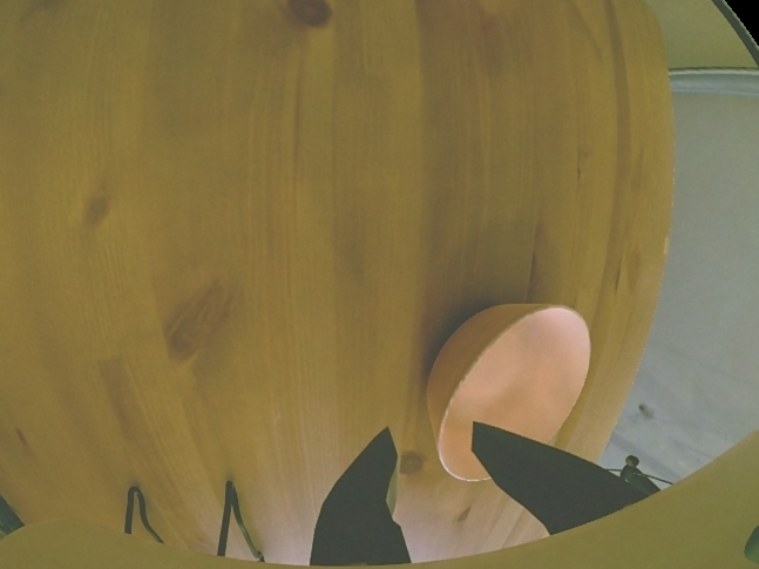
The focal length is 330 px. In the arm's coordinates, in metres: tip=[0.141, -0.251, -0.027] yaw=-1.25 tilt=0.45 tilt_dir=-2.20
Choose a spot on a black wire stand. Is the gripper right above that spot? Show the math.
Black wire stand: at (229, 501)
Going straight down, the gripper lands at: (378, 367)
Gap right in the image ≈ -0.107 m
Gap up in the image ≈ -0.067 m
Image right, in the arm's axes = (cos(yaw), sin(yaw)) = (cos(-1.25), sin(-1.25)) = (0.315, -0.949)
Image up, in the arm's axes = (-sin(yaw), cos(yaw)) = (0.949, 0.315)
Move = gap right · image right + gap up · image up = -0.107 · (0.315, -0.949) + (-0.067) · (0.949, 0.315) = (-0.097, 0.080) m
Goal = tip + move = (0.141, -0.251) + (-0.097, 0.080) = (0.044, -0.171) m
Distance to move = √((-0.097)² + 0.080²) = 0.126 m
Lined up (within 0.02 m)? 0.126 ≥ 0.02, so no
